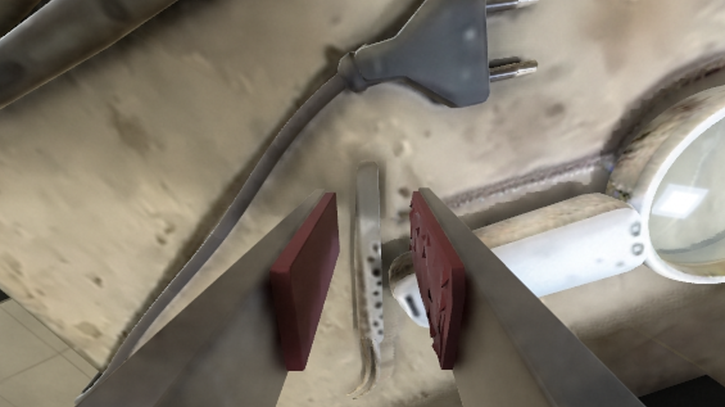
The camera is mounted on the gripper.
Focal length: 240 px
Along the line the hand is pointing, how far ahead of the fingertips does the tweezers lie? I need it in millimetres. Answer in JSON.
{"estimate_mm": 15}

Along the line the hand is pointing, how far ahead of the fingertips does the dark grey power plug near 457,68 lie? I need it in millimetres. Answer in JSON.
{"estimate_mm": 6}

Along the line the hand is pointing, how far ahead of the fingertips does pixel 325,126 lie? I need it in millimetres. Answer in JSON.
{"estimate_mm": 19}

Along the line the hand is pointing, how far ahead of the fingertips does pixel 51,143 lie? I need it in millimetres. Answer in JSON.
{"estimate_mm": 18}

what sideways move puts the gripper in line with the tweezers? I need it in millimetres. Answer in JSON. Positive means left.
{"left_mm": 2}

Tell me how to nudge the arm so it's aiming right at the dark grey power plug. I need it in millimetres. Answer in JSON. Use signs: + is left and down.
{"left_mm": -25, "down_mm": -46}

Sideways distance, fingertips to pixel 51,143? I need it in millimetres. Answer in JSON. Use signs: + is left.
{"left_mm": 120}

